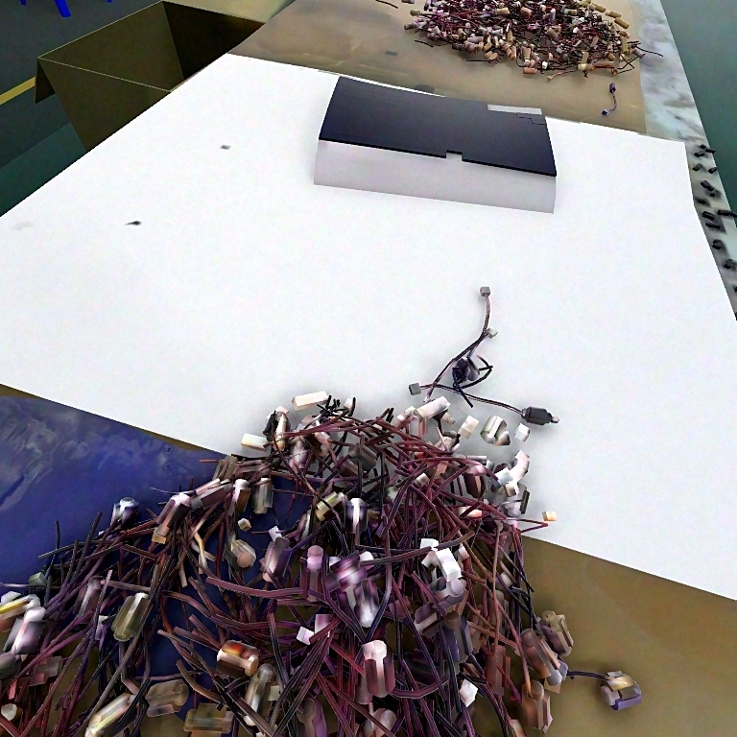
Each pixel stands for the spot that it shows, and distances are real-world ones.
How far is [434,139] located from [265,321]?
16.6 centimetres

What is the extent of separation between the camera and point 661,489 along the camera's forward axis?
5.99 inches

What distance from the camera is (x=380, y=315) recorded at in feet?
0.63

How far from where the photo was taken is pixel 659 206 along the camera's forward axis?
255 millimetres

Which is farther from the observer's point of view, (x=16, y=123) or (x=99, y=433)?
(x=16, y=123)

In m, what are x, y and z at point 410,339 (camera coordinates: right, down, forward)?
(0.019, -0.013, 0.185)

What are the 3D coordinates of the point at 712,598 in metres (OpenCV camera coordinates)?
(0.114, 0.076, 0.133)

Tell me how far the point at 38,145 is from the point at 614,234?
208.0 cm

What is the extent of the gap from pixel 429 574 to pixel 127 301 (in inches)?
6.83

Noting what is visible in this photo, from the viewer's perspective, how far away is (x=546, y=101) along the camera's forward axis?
12.97 inches

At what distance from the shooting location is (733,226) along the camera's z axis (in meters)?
0.25

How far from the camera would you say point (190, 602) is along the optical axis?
0.369ft

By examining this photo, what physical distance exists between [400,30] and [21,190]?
1612 millimetres

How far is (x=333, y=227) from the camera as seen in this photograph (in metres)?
0.23

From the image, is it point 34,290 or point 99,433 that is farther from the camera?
point 34,290

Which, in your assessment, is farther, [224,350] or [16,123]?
[16,123]

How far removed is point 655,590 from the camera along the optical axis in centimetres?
13.3
